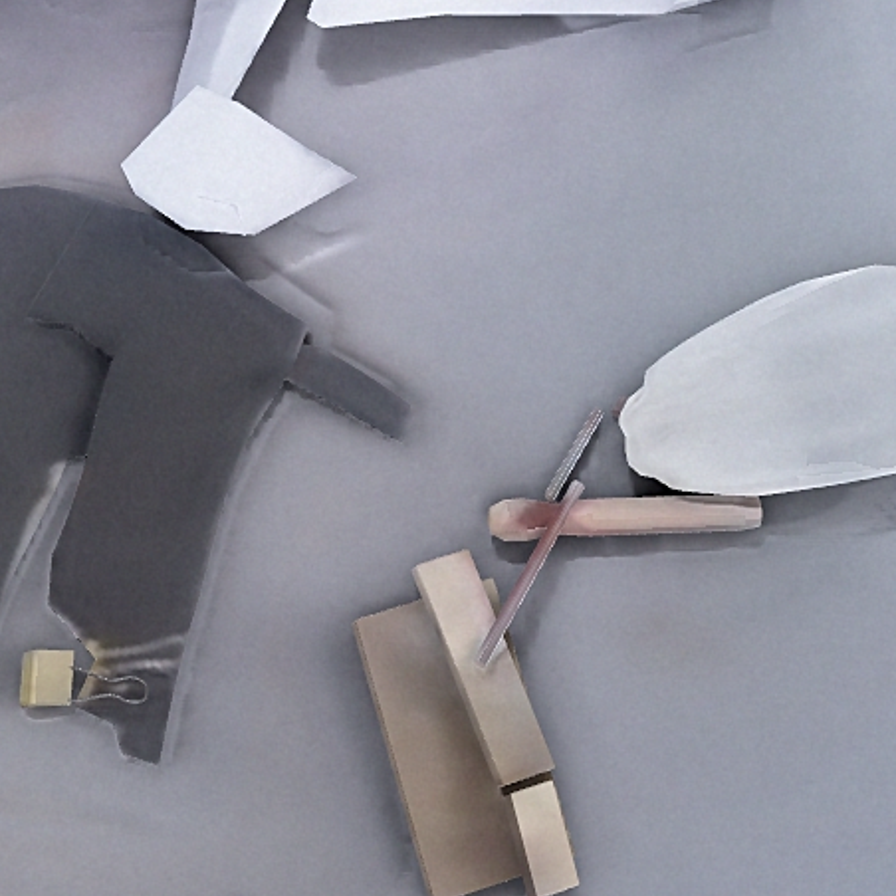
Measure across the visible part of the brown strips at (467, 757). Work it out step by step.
True span ≈ 14.0 cm
Endpoints: (425, 606), (502, 881)
Apparent span = √((502 - 425)² + (881 - 606)²) = 286 px
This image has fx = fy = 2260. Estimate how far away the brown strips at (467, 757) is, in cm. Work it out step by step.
Depth = focal length × true span / apparent span = 2260 × 14.0 / 286 = 110.6 cm
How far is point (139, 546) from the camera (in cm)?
112.5
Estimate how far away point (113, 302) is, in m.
1.150
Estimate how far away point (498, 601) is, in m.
1.138
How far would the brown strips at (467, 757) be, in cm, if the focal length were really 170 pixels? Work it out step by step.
Depth = focal length × true span / apparent span = 170 × 14.0 / 286 = 8.3 cm
